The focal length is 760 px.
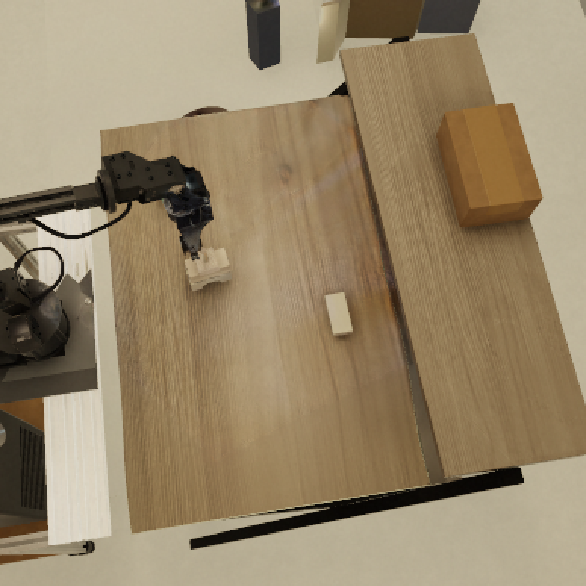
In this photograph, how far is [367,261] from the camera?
1.16 meters

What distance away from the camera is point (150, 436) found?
107.1 centimetres

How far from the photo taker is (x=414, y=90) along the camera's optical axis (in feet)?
3.62

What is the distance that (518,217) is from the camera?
102.9 cm

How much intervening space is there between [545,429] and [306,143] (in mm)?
572

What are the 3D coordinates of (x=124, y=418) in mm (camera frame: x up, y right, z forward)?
(-176, -236, 1079)

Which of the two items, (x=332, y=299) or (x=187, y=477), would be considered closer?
(x=187, y=477)

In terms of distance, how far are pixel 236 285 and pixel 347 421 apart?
0.848 ft

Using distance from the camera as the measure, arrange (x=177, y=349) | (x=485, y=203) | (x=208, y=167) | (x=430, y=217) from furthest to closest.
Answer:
1. (x=208, y=167)
2. (x=177, y=349)
3. (x=430, y=217)
4. (x=485, y=203)

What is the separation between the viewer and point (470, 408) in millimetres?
959

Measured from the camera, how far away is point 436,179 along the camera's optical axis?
3.474 feet

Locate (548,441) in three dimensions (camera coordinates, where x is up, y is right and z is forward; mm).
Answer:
(-182, 315, 947)

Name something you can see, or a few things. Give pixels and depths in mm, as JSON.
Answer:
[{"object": "cardboard box", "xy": [473, 159], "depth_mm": 997}]

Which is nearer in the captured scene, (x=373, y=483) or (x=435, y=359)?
(x=435, y=359)

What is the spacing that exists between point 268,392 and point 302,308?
0.14 meters

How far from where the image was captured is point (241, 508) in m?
1.04

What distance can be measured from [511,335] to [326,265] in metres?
0.30

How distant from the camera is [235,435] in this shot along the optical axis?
1.07 meters
